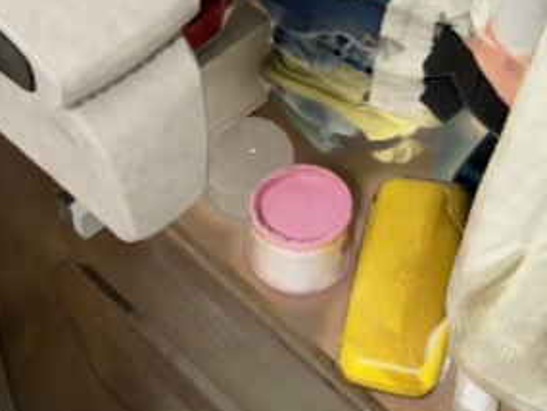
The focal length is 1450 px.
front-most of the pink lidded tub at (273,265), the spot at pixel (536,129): spot at pixel (536,129)
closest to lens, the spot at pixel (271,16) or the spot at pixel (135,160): spot at pixel (135,160)
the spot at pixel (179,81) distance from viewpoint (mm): 480
